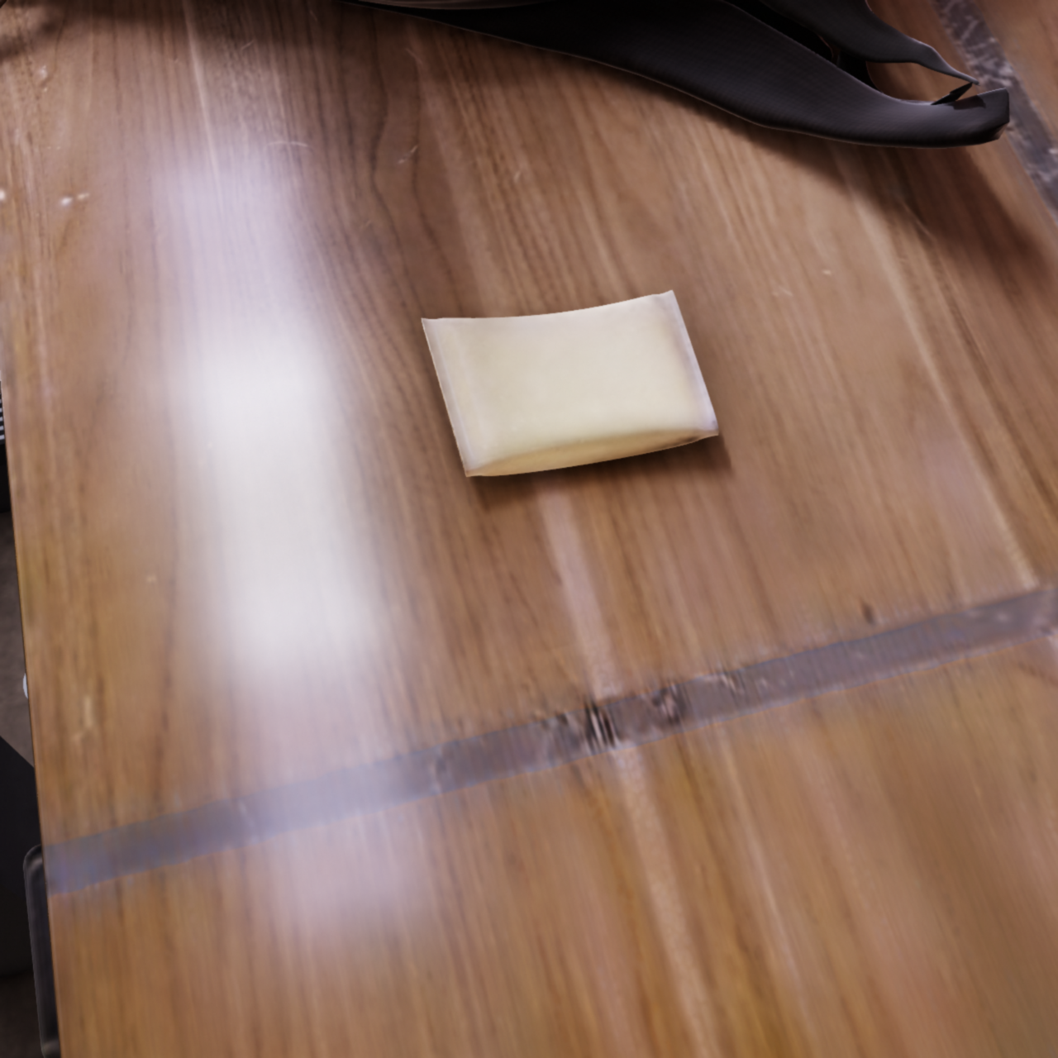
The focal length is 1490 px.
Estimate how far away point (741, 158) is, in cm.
69.6
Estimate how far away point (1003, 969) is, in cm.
52.2
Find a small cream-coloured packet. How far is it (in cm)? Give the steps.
Pixel: (598, 383)
Edge pixels: (443, 399), (700, 370)
Span in pixels = sqrt((700 - 443)^2 + (399 - 370)^2) = 259 px
Real span ≈ 10.6 cm
Depth = focal length * real span / span in pixels = 1490 * 10.6 / 259 = 61.0 cm
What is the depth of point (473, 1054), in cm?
51.7
